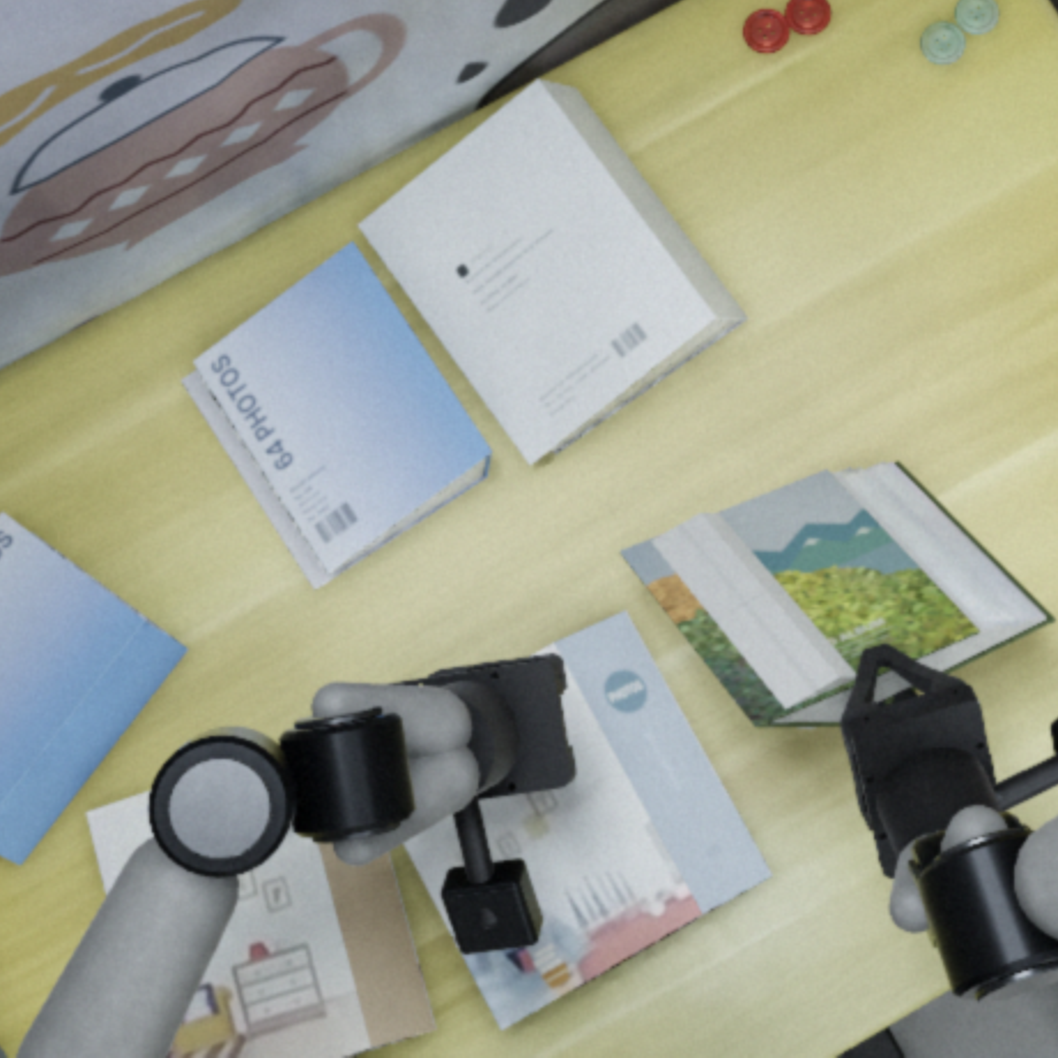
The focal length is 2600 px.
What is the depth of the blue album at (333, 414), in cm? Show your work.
True span ≈ 15.7 cm
Edge pixels: (264, 308), (408, 528)
Span in the image = √((408 - 264)² + (528 - 308)²) = 263 px
Distance from the camera = focal length · true span / span in the image = 2600 · 15.7 / 263 = 155.2 cm
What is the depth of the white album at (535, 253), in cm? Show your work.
True span ≈ 18.7 cm
Edge pixels: (455, 146), (641, 394)
Span in the image = √((641 - 455)² + (394 - 146)²) = 310 px
Distance from the camera = focal length · true span / span in the image = 2600 · 18.7 / 310 = 156.8 cm
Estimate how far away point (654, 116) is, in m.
1.597
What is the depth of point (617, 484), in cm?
154.6
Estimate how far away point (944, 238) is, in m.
1.578
